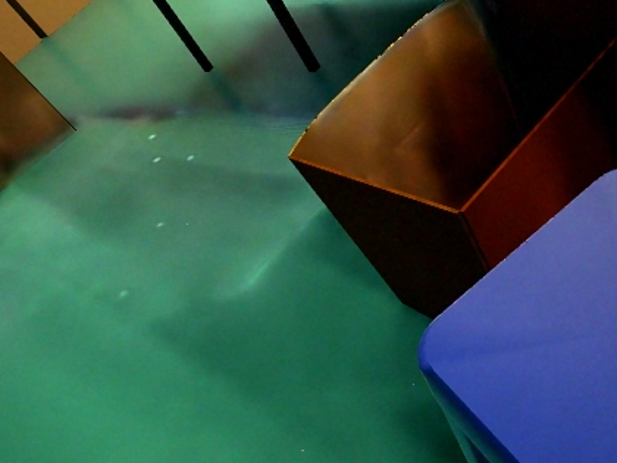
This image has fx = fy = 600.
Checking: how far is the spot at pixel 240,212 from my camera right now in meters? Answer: approximately 1.551 m
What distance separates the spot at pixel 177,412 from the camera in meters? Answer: approximately 1.174 m
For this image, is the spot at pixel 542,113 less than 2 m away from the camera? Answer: yes
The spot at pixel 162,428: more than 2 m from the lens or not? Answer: no
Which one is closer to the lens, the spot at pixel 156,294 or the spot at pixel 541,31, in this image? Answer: the spot at pixel 541,31
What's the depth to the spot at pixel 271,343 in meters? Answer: approximately 1.169 m
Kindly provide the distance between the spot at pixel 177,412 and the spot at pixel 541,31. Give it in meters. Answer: approximately 0.959 m
